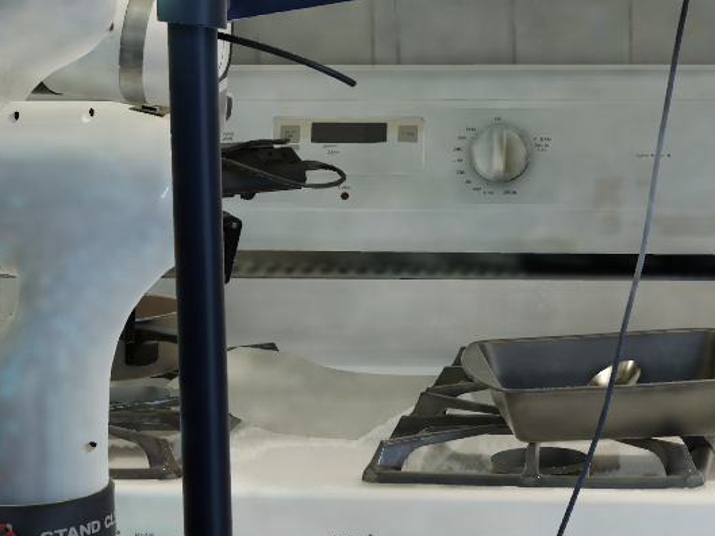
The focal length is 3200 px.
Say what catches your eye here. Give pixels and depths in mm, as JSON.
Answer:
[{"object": "stove dial", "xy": [495, 154], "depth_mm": 2890}, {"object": "burner grate", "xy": [385, 459], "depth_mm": 2479}]

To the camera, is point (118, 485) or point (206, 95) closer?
point (206, 95)

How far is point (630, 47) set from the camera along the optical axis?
9.807ft

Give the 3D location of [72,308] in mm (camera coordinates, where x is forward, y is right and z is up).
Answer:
(1979, -176, -25)

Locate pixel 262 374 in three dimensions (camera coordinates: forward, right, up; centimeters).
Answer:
(281.3, -8.3, -9.4)

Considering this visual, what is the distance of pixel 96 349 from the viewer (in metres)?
2.00

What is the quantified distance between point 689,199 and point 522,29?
0.25m

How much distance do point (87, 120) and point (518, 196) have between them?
0.97 meters

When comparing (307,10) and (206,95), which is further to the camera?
(307,10)

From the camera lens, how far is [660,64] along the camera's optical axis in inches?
117.58

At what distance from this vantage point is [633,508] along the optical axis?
2385 mm

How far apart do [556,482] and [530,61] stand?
2.198ft

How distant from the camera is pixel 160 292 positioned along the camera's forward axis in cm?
303.0

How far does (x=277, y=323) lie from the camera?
3010 mm

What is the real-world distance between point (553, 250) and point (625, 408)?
46.2 centimetres

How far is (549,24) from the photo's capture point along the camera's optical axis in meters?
3.00

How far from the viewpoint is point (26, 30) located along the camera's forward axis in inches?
79.48

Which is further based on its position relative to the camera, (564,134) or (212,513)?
(564,134)
